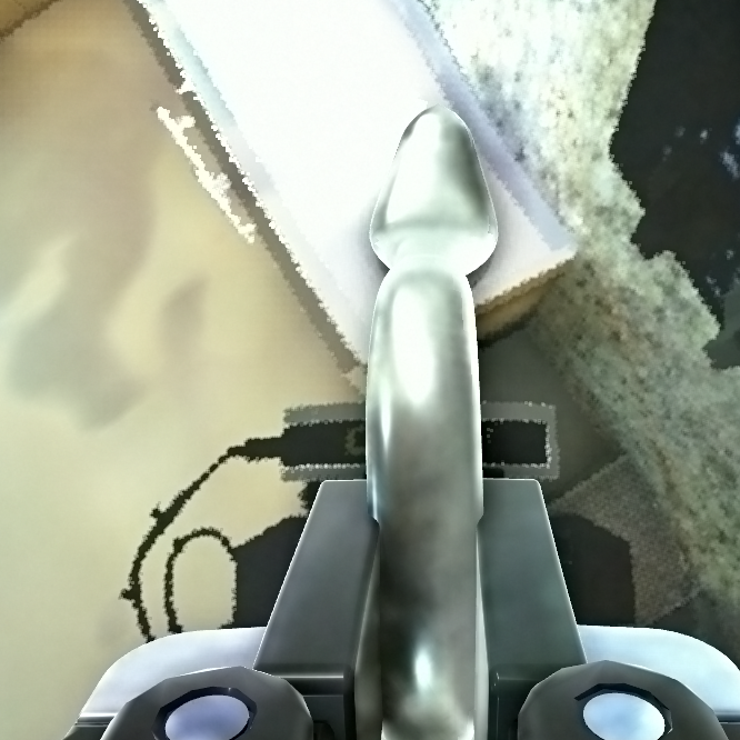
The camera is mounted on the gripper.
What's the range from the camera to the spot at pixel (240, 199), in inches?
4.7 inches
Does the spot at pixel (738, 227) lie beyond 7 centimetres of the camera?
yes
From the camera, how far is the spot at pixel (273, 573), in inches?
4.4 inches
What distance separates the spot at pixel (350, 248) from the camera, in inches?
4.6 inches
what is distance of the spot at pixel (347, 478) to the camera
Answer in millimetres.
113 millimetres
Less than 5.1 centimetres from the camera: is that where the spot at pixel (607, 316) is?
no
